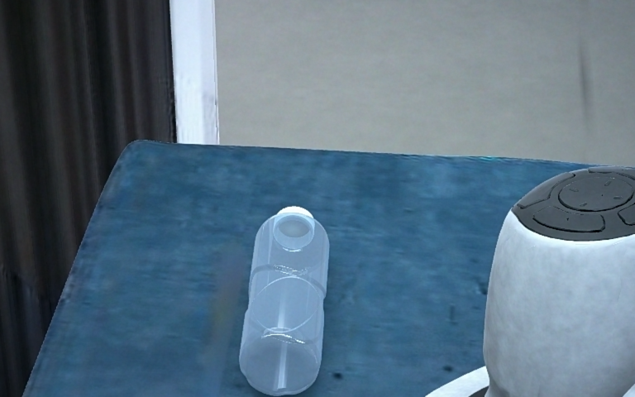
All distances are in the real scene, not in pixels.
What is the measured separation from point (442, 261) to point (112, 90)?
61.6 cm

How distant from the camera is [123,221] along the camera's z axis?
135.9 cm

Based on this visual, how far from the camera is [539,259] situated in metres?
0.726

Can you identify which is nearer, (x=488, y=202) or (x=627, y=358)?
(x=627, y=358)

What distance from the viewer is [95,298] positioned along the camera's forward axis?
4.179ft

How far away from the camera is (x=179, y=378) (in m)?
1.198

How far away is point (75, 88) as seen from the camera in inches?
69.93

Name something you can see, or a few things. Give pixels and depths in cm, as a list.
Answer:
- translucent plastic bottle [271, 333]: 115.2 cm

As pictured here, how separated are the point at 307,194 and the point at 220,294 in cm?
14.9

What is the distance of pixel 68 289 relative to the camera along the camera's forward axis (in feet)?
4.213

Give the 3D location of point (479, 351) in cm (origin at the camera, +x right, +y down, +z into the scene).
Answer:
(11.4, 10.8, 122.4)

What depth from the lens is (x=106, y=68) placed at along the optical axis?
1800 mm

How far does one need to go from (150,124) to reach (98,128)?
0.281 feet

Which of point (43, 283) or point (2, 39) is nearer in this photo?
point (2, 39)

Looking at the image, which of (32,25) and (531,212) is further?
(32,25)

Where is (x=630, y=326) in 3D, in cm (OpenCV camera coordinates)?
(13.1, 5.3, 72.8)

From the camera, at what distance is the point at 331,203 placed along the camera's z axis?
1382 millimetres

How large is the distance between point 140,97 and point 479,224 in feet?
2.004
